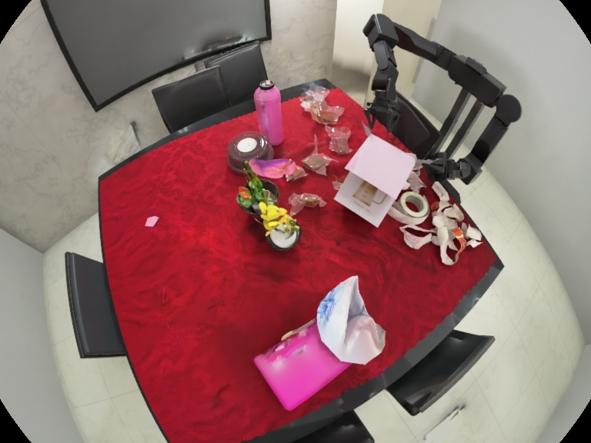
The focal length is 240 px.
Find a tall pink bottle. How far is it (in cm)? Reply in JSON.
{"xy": [270, 97], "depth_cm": 80.3}
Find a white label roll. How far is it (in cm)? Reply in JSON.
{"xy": [417, 197], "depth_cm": 84.8}
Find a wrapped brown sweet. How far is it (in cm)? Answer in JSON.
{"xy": [339, 146], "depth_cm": 98.3}
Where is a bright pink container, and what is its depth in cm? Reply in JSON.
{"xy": [297, 377], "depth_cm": 51.3}
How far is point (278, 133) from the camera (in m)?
0.979
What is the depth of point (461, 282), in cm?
73.2
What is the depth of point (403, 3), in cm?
88.2
